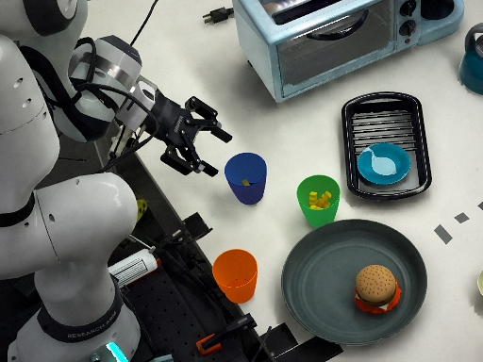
How far into the scene is the blue cup at (255, 192), counting from the camera? Give it in feet. Leave out the unit.

6.3

How far should the jaws open to grab the small teal saucer? Give it in feet. Leave out the unit.

0.3

Give me the depth of the orange cup at (236, 275). Give it in feet. Leave out the unit.

6.1

